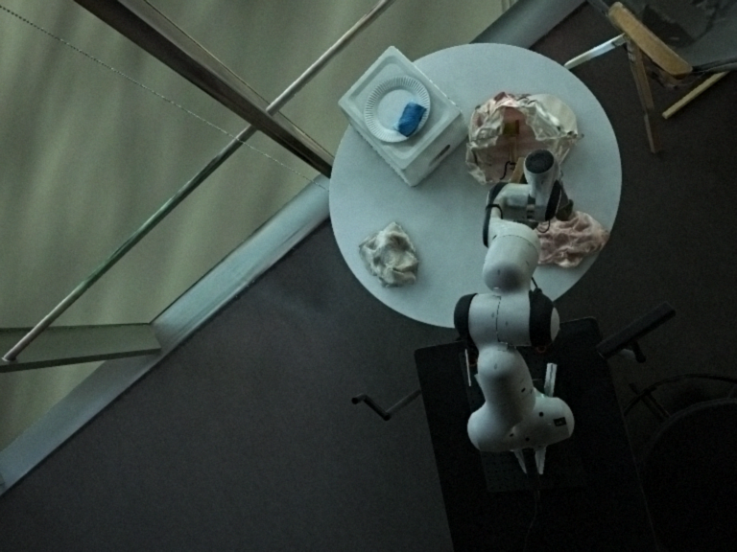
| lens-to-white towel located at (391, 264) distance | 1.64m. |
| lens-to-white bag located at (533, 114) distance | 1.48m. |
| lens-to-chair located at (698, 30) distance | 1.80m. |
| lens-to-white plate located at (390, 93) distance | 1.59m. |
| lens-to-white box located at (419, 159) distance | 1.56m. |
